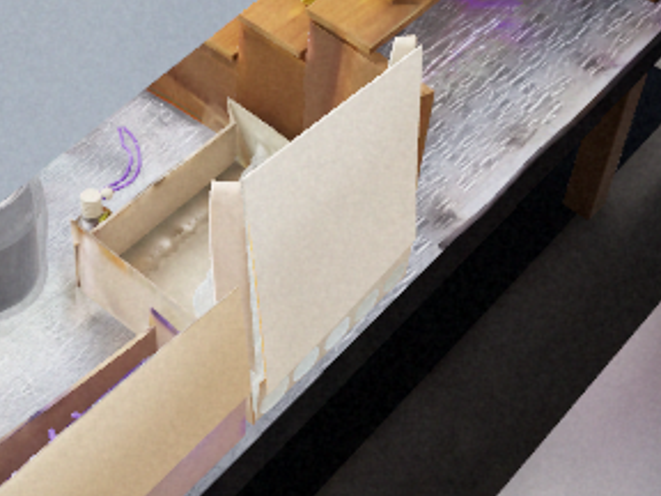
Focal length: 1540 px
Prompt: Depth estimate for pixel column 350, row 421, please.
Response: ~1.72 metres

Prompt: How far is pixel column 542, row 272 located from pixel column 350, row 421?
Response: ~0.33 metres

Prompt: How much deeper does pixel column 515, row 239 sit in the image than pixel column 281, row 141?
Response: ~0.53 metres

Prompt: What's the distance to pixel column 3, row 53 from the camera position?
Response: ~0.69 metres

